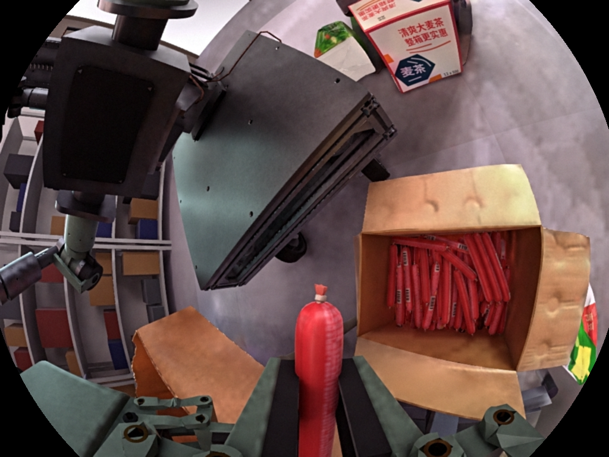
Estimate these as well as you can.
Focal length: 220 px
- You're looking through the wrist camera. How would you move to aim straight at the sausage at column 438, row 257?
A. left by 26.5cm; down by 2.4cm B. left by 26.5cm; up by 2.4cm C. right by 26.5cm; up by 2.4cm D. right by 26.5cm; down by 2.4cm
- C. right by 26.5cm; up by 2.4cm
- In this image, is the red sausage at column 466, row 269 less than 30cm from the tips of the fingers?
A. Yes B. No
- B. No
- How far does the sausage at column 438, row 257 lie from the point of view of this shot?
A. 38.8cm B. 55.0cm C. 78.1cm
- A. 38.8cm
